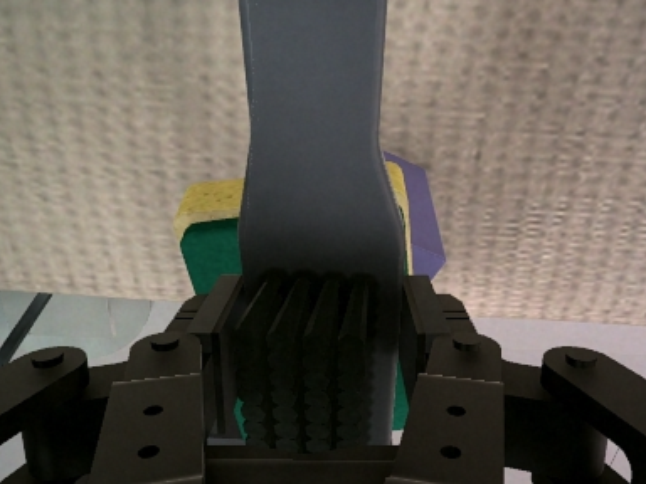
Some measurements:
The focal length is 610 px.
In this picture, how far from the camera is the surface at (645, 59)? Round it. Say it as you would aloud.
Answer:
Twenty-six centimetres.
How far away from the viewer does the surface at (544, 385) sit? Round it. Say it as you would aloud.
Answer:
Ten centimetres.
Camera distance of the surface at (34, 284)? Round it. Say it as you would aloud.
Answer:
Thirty-three centimetres.
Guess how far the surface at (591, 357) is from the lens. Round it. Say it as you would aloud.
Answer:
Ten centimetres.
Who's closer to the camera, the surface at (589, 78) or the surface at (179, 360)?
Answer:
The surface at (179, 360).
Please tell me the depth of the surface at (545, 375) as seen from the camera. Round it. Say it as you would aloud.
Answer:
Ten centimetres.
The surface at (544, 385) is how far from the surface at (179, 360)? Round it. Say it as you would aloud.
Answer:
Six centimetres.
